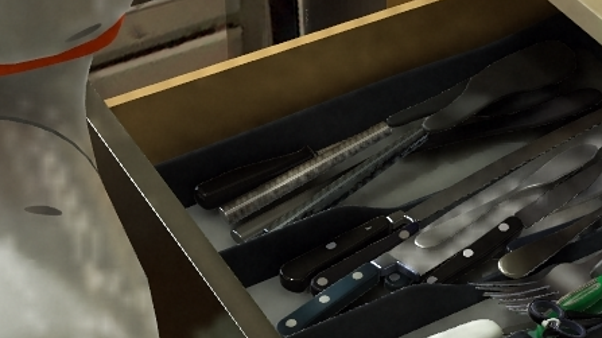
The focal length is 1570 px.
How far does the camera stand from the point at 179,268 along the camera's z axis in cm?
102.3

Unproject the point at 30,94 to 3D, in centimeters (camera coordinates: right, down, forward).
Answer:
(-10.3, -2.8, 60.8)

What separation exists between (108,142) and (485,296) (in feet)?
0.974

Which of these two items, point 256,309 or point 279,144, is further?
point 279,144

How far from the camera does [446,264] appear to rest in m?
1.168

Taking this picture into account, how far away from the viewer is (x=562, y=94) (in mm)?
1352

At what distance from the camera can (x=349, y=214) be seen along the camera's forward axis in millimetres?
1200

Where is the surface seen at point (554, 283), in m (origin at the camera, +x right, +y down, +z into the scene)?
(0.186, 0.084, 1.146)

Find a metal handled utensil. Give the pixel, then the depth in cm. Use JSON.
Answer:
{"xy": [239, 212], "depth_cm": 123.3}

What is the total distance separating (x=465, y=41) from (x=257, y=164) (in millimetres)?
229

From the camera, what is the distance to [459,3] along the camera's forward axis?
4.383 feet

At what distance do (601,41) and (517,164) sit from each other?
0.169 m

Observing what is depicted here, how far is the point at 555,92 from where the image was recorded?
4.390 ft

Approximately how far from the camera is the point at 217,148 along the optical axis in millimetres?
1254

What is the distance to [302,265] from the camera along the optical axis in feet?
3.852

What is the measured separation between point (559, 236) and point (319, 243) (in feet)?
0.596

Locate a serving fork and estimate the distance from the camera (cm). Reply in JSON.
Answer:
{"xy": [566, 272], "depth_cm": 115.1}
